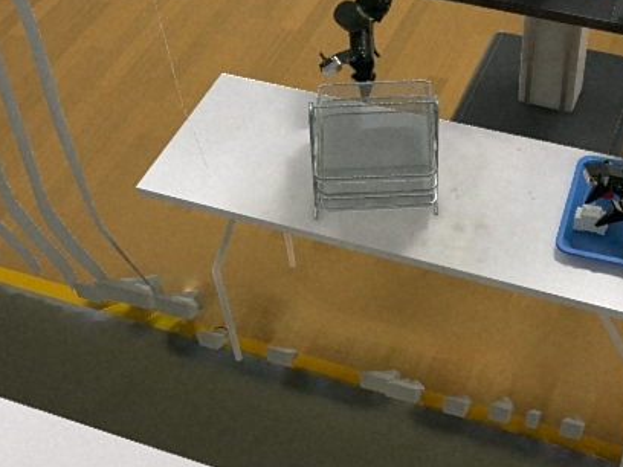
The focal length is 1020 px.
Give me the depth of the silver mesh rack near (373, 121). Measure in metres.
Answer: around 2.27 m
What's the depth to the surface at (254, 116), in metres?
Answer: around 2.53 m
How far is the surface at (596, 66) from me, looking through this camera, in metres?
Answer: around 3.17 m
